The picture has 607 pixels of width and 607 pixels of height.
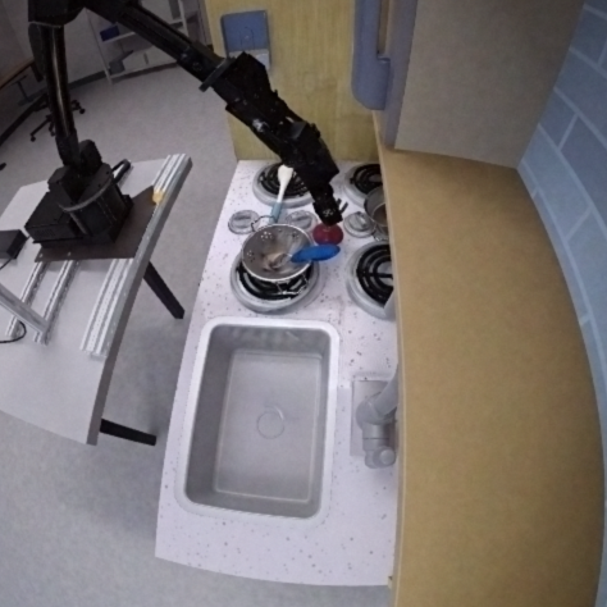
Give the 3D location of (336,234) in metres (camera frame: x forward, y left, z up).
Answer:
(0.486, -0.049, 0.104)

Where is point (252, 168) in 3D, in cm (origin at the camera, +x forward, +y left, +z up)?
(60.1, 10.0, 26.5)

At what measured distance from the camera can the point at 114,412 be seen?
0.962 metres

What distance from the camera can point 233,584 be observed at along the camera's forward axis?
2.274ft

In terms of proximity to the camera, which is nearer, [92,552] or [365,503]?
[365,503]

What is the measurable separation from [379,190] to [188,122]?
1902 mm

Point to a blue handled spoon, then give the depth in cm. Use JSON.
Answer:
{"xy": [314, 254], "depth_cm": 39.2}

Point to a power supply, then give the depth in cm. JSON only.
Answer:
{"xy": [5, 238], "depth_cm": 47.5}

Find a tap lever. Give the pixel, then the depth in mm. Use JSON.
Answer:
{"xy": [383, 455], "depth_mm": 256}

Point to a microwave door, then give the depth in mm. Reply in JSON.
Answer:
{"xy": [387, 87], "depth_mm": 210}

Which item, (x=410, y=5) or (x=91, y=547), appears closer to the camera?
(x=410, y=5)

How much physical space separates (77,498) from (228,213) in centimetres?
109.2

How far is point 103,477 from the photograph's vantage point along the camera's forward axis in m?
0.850

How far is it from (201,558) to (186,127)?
86.19 inches

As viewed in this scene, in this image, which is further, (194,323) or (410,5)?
(194,323)

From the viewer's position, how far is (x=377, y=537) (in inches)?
11.70

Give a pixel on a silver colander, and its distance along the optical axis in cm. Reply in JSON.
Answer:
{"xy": [254, 242], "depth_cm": 44.5}

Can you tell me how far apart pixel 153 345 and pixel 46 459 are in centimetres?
64.6

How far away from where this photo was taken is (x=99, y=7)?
0.172 m

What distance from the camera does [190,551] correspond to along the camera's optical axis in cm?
29.2

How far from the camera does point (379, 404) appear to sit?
0.278 meters

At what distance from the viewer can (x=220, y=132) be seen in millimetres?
1737
